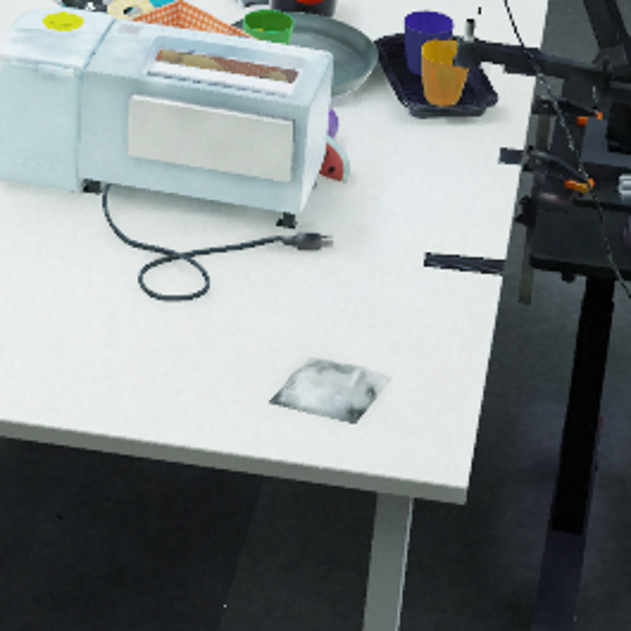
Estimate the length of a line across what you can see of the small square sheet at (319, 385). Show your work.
Real size ≈ 11.7 cm
Opposite edges: (288, 378), (374, 399)
Size in the image = √((374 - 288)² + (399 - 378)²) = 89 px
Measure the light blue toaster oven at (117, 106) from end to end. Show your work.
Real size ≈ 46.4 cm
Opposite edges: (0, 87), (325, 142)
Size in the image = √((325 - 0)² + (142 - 87)²) = 330 px
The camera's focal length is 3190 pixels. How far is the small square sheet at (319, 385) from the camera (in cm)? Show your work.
Depth = focal length × real size / size in the image = 3190 × 11.7 / 89 = 419.4 cm
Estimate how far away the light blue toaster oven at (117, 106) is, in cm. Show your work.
Depth = focal length × real size / size in the image = 3190 × 46.4 / 330 = 448.5 cm
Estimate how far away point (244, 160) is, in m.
4.422
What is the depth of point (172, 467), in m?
5.333
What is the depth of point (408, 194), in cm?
459.2
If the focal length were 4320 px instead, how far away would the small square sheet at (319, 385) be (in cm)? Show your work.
Depth = focal length × real size / size in the image = 4320 × 11.7 / 89 = 567.9 cm
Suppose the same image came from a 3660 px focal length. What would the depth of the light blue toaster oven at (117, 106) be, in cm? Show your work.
Depth = focal length × real size / size in the image = 3660 × 46.4 / 330 = 514.6 cm
